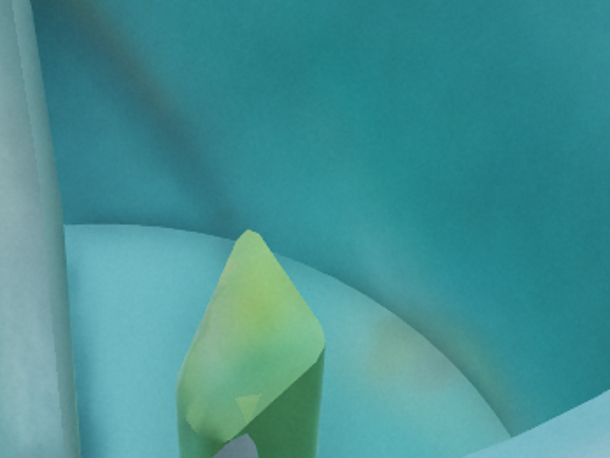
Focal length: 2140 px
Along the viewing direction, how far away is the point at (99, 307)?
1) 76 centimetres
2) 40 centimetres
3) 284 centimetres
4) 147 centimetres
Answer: 2
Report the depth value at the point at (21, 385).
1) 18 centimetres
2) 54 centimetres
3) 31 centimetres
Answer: 3
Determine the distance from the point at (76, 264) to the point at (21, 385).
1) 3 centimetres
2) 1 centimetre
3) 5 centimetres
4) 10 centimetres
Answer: 4
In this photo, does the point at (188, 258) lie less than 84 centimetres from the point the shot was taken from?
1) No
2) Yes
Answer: 2
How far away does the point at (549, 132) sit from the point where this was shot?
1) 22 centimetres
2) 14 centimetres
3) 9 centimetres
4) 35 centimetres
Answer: 4
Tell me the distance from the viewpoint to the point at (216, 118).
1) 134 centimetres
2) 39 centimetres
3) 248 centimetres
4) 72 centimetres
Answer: 2
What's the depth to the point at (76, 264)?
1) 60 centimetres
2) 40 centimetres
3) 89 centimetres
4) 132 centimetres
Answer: 2
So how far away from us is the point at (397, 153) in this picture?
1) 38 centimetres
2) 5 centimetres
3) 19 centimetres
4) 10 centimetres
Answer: 1
